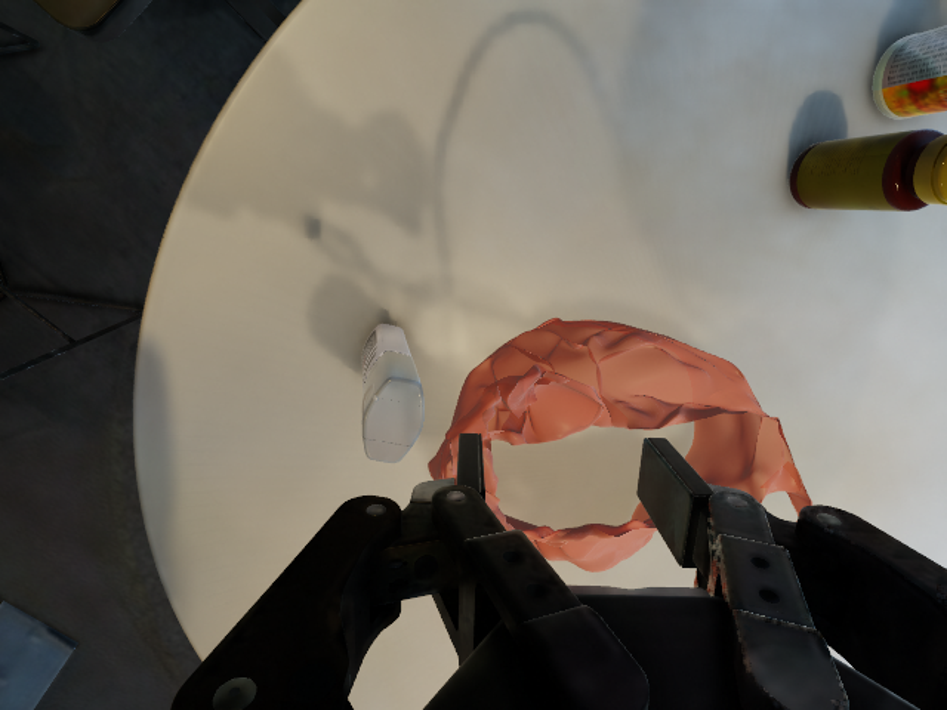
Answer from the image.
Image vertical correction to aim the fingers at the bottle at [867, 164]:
Up
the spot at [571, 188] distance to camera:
35.8 cm
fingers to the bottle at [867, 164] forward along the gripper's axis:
18.8 cm
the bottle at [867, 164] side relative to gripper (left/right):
Right
